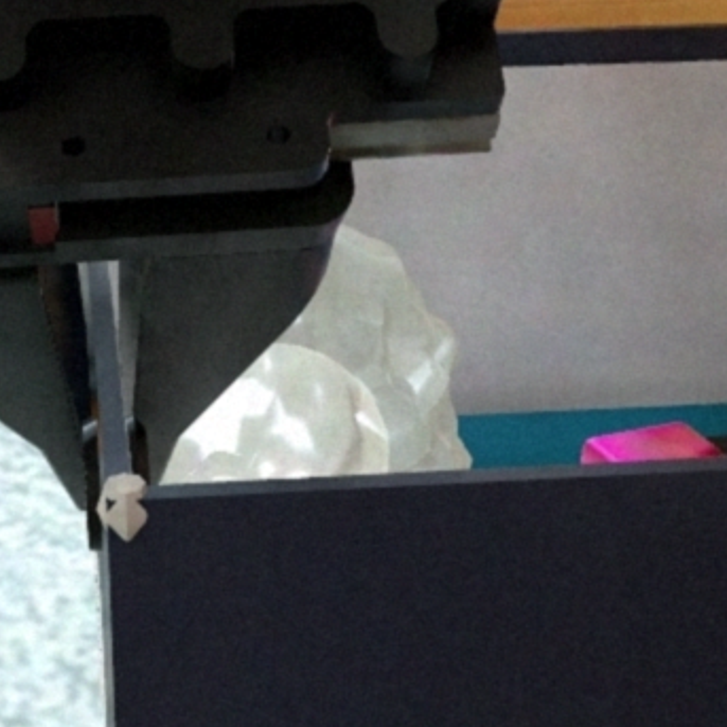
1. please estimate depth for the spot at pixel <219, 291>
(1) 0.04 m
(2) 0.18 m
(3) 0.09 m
2
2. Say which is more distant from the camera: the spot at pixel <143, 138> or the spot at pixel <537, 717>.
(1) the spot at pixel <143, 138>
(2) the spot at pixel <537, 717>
2
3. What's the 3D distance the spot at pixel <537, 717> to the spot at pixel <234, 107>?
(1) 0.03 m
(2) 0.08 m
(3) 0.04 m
2
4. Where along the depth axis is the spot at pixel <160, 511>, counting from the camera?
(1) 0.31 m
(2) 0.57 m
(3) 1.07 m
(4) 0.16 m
4
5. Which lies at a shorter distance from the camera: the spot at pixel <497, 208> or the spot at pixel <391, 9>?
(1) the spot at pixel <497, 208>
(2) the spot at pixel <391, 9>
2
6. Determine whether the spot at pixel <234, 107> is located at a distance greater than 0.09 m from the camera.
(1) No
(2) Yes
2
